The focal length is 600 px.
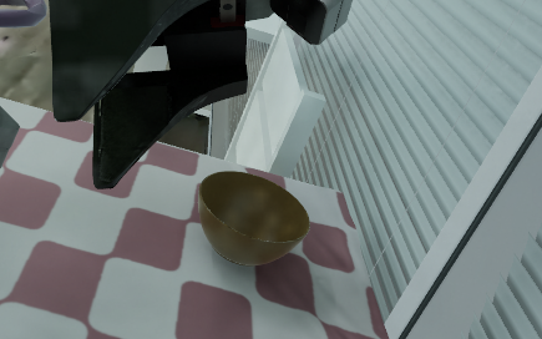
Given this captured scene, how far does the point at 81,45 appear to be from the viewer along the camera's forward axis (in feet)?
0.892

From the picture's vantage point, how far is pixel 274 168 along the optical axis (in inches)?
34.21

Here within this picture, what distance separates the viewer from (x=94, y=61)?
0.273 metres

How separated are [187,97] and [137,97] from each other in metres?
0.032

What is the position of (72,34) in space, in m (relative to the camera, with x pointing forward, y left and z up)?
(0.271, 0.095, 0.065)

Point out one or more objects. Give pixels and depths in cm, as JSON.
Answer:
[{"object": "brown bowl", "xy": [264, 219], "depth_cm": 66.7}]

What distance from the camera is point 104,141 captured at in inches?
14.18

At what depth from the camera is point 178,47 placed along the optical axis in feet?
1.192

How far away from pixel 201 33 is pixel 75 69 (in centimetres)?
10.1

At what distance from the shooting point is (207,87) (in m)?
0.383

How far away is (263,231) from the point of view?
0.663 metres

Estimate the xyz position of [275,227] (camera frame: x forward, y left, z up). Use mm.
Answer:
(660, -2, -62)

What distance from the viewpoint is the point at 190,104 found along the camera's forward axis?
37.9cm

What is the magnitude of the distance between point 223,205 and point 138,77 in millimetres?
295
